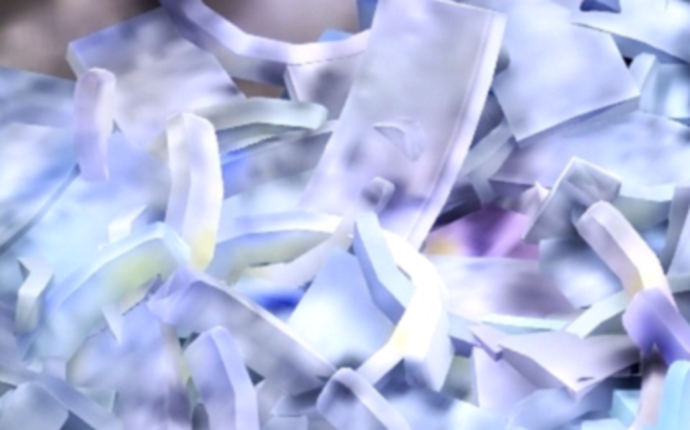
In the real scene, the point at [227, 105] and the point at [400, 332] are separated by 77mm, point to point.
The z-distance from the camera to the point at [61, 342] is 862mm.
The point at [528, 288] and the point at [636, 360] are 35mm apart.
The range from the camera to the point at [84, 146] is 895mm.
